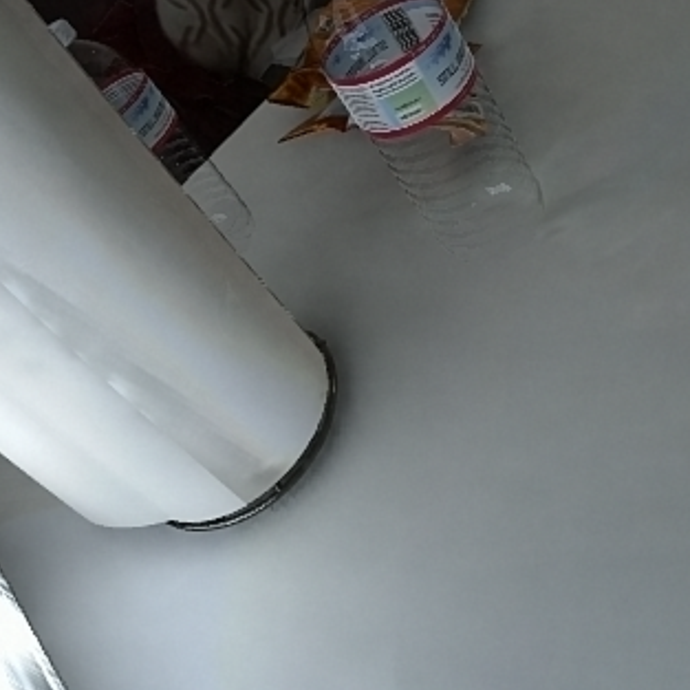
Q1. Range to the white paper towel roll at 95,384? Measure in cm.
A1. 34.8

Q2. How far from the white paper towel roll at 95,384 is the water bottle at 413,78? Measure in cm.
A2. 18.7

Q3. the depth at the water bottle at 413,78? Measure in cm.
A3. 36.4

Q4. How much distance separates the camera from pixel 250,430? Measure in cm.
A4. 39.4

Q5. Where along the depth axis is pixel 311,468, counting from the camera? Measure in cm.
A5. 43.2

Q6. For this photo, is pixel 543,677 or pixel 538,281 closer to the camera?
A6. pixel 543,677

